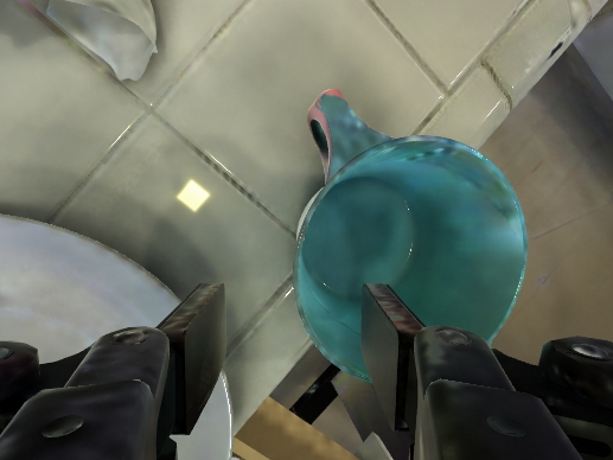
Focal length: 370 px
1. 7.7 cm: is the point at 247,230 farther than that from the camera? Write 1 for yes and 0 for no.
1
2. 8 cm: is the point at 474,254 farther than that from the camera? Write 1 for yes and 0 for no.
1
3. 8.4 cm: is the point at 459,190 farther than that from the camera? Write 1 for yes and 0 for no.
1
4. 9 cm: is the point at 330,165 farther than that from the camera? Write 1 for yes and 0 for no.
1
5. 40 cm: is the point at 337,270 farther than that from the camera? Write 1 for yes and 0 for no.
0
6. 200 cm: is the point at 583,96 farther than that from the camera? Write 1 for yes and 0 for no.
0
